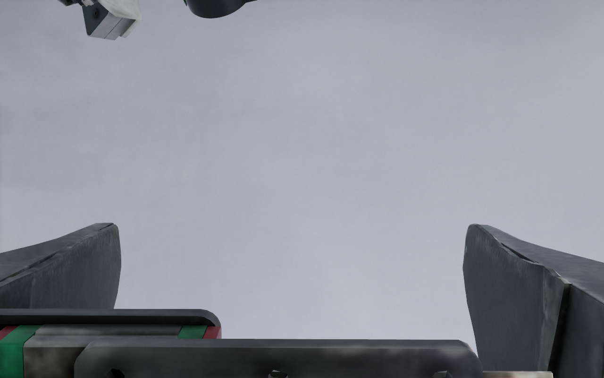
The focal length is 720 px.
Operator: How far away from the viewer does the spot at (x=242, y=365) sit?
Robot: 8.8 cm
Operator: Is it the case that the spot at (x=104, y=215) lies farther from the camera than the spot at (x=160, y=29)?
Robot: no
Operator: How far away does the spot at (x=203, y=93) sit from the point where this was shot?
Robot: 91.4 cm
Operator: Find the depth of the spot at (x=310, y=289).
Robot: 79.8 cm
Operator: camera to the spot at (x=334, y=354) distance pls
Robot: 8.8 cm
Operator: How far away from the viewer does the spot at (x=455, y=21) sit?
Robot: 100.7 cm
